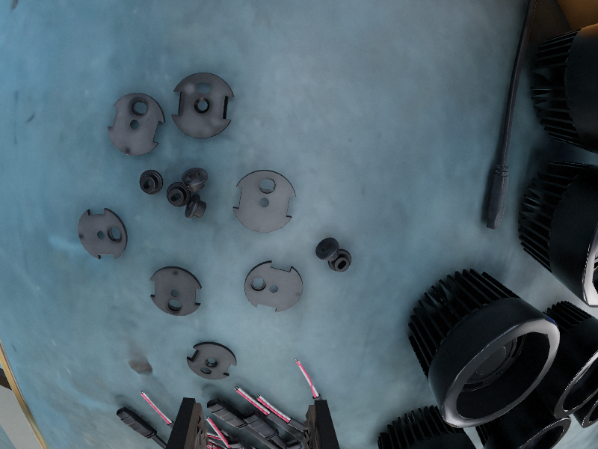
How far forward must the end effector still travel before its fingertips draw even with the notched disc at (194,364)?
A) 0.004m
B) 0.010m
C) 0.021m
D) 0.045m
=> D
how much further forward from fingertips to the black finned heat sink at (513,347)
=> 0.010m
does the spot at (306,221) fall within 0.036m of gripper tips
A) No
B) Yes
=> A
For the gripper to line up with the black finned heat sink at (513,347), what vertical move in the gripper's frame is needed?
=> 0.013m up
Figure out whether the black finned heat sink at (513,347) lies left or right of the hand.
A) left
B) right
=> B
